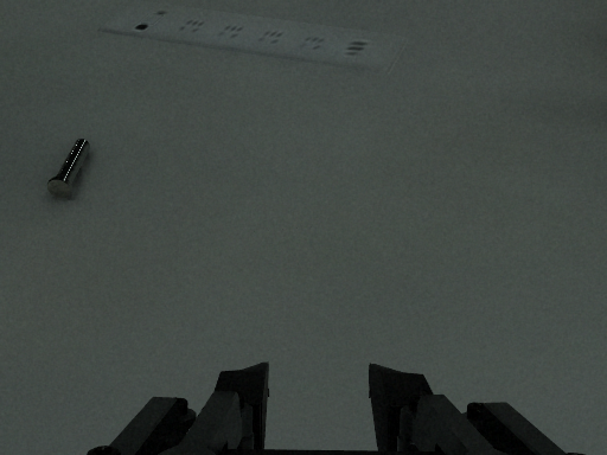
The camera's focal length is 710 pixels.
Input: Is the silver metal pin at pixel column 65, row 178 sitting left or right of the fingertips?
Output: Left!
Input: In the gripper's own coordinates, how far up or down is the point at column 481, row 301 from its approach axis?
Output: Down by 14 mm.
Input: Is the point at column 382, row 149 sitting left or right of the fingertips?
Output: Right!
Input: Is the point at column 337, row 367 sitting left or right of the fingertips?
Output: Right!
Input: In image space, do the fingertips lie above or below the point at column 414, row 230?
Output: Below.
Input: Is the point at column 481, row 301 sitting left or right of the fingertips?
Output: Right!
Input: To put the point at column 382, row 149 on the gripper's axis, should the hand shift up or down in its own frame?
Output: Up.
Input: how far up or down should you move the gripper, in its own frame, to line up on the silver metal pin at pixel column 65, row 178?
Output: Up by 56 mm.
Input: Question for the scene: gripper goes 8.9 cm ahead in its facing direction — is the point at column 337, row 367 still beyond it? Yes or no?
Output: yes
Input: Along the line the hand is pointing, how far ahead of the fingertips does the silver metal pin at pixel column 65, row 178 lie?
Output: About 279 mm.
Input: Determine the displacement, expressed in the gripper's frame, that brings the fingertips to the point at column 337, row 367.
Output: Right by 16 mm, down by 43 mm, forward by 151 mm.
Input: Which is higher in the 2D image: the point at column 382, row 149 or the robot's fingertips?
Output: The point at column 382, row 149.
